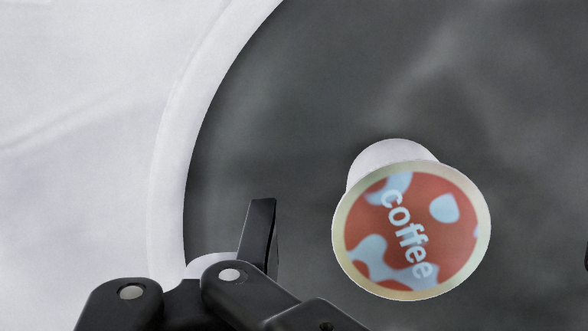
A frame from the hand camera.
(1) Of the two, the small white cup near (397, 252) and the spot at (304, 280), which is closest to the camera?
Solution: It's the small white cup near (397, 252).
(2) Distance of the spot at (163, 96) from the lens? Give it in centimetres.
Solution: Roughly 39.3 cm from the viewpoint.
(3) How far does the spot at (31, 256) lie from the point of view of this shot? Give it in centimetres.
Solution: Around 44.1 cm.
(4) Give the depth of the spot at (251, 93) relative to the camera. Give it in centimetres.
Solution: The spot at (251, 93) sits about 21.2 cm away.
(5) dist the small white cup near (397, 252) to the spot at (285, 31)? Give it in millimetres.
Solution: Just about 87 mm.
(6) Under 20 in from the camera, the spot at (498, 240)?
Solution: Yes.
